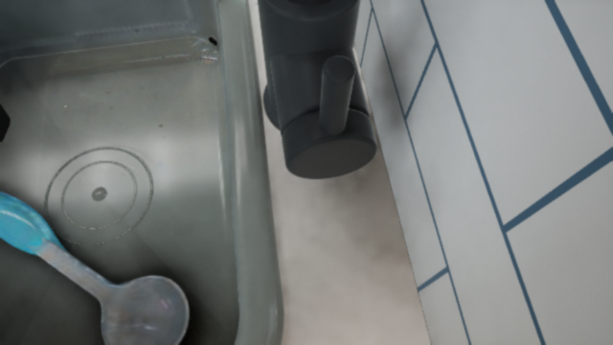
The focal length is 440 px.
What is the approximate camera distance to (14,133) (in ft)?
0.827

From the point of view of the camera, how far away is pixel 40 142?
25.0cm

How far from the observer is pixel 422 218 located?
14.2 cm

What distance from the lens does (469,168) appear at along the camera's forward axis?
0.103 metres

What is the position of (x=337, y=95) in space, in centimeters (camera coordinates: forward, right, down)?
(10.6, 0.7, -1.9)

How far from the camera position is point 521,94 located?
7.8cm

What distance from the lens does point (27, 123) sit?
255 mm

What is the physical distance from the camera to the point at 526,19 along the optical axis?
0.074 meters

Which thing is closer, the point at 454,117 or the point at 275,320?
the point at 454,117

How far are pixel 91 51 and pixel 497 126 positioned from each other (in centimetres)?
26.4

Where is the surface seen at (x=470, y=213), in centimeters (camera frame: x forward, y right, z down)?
(10.6, 3.9, 1.0)

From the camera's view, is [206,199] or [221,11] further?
[206,199]

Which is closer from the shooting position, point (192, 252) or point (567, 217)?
point (567, 217)

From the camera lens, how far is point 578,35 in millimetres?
63

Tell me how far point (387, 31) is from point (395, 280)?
0.088m

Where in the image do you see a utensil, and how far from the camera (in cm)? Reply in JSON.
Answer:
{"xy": [166, 322], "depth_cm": 20.4}

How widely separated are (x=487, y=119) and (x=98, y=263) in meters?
0.201

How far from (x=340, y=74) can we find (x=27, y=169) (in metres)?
0.216

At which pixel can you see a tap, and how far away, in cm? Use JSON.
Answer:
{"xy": [343, 135], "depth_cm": 12.4}
